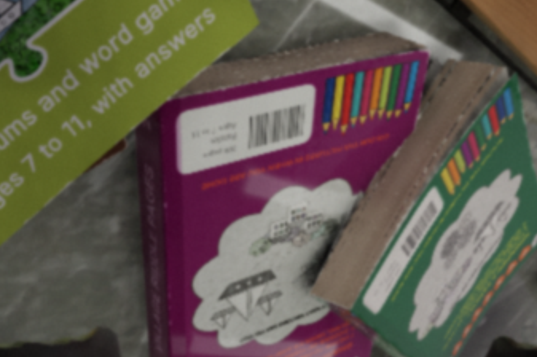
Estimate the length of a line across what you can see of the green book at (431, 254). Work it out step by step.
True span ≈ 14.1 cm
Opposite edges: (381, 347), (520, 95)
Span in pixels = √((520 - 381)² + (347 - 95)²) = 288 px
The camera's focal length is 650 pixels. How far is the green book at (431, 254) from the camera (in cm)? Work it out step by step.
Distance = focal length · true span / span in pixels = 650 · 14.1 / 288 = 31.8 cm
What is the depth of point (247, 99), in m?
0.244
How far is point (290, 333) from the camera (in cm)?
32.9
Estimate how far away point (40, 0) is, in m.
0.170
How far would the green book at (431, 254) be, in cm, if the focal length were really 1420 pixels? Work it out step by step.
Distance = focal length · true span / span in pixels = 1420 · 14.1 / 288 = 69.5 cm
